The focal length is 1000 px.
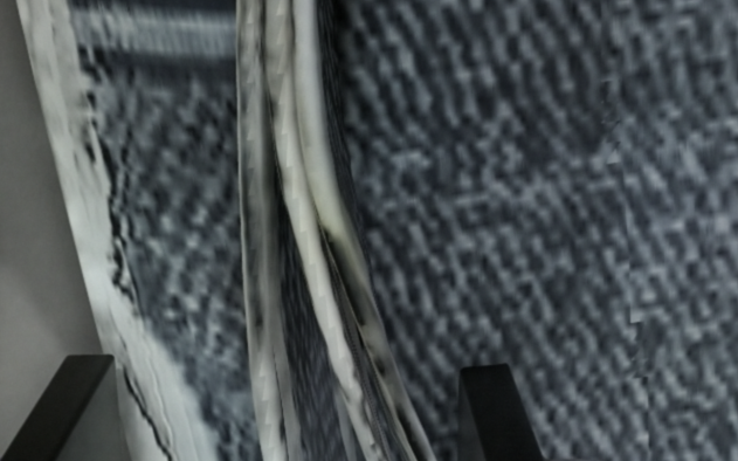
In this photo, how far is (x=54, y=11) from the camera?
0.441 feet

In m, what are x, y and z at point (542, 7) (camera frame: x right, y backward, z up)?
(0.022, -0.130, 0.029)

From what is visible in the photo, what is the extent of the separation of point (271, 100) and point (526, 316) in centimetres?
5.5

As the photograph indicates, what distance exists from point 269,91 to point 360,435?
0.04 meters

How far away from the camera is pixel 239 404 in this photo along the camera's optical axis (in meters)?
0.15

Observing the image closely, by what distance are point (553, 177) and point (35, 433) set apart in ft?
0.25

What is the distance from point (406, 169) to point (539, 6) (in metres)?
0.03

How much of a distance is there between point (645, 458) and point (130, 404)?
0.08 meters

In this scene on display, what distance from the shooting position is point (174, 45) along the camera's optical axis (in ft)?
0.45

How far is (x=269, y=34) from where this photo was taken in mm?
104

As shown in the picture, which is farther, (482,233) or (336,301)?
(482,233)

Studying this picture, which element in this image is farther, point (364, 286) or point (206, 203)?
point (206, 203)

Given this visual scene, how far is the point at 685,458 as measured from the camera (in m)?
0.15

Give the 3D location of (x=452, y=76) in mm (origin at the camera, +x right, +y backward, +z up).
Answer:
(11, -132, 20)

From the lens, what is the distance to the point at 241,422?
0.503 ft

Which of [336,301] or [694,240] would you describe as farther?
[694,240]

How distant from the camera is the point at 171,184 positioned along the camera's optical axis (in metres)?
0.14

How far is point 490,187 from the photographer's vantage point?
5.42 inches

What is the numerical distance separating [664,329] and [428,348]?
0.114 ft

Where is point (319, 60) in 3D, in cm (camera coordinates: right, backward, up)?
(-0.6, -11.2, 1.9)

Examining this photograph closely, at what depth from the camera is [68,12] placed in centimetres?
13.5
